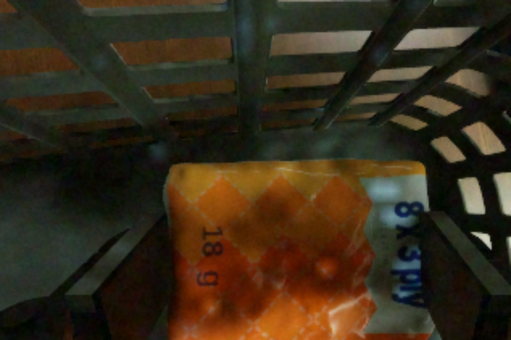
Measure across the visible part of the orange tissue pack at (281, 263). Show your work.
True size ~ 6.7 cm
Opposite edges: (171, 268), (420, 259)
Size in the image = sqrt((420 - 171)**2 + (268 - 259)**2) = 249 px
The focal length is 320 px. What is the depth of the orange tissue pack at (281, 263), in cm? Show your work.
Distance = focal length * true size / size in the image = 320 * 6.7 / 249 = 8.6 cm
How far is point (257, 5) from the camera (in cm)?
6.4
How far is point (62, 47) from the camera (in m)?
0.07
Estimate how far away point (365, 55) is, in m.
0.09
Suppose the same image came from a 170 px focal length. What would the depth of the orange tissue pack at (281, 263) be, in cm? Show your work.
Distance = focal length * true size / size in the image = 170 * 6.7 / 249 = 4.6 cm
